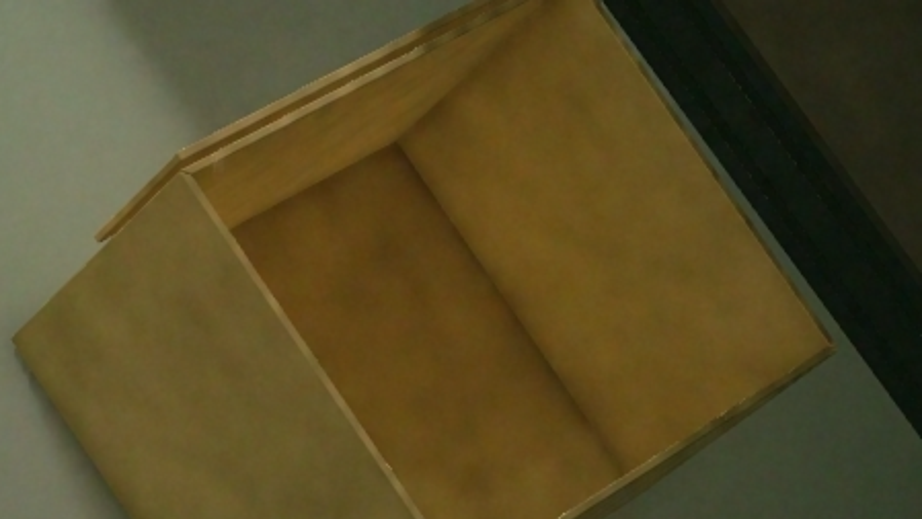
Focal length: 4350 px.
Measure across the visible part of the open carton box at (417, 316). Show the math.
Actual size ≈ 29.2 cm
Edges: (127, 511), (689, 135)
Apparent size = √((689 − 127)² + (511 − 135)²) = 676 px
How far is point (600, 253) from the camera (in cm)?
192.4
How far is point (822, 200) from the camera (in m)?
2.126
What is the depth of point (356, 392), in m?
1.915
